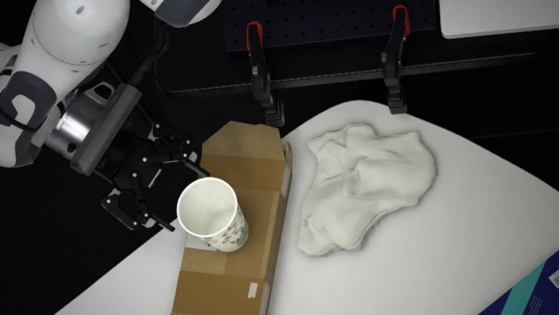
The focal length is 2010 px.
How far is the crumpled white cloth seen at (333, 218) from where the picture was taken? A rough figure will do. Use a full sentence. The crumpled white cloth seen at (333, 218) has a depth from the camera of 9 ft.
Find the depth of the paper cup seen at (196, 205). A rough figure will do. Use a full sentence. The range from the camera to the paper cup seen at (196, 205) is 9 ft.
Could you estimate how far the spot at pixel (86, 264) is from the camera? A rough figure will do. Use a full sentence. The estimated depth of the spot at pixel (86, 264) from the camera is 12 ft.
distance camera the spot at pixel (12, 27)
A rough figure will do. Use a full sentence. In camera coordinates, the spot at pixel (12, 27) has a depth of 13 ft.
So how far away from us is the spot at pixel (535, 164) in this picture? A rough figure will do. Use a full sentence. The distance from the camera to the spot at pixel (535, 164) is 12 ft.
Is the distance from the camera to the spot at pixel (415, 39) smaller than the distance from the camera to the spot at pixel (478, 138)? Yes.
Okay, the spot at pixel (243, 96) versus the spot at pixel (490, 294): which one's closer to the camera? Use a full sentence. Of the spot at pixel (243, 96) and the spot at pixel (490, 294), the lower depth value goes to the spot at pixel (490, 294).
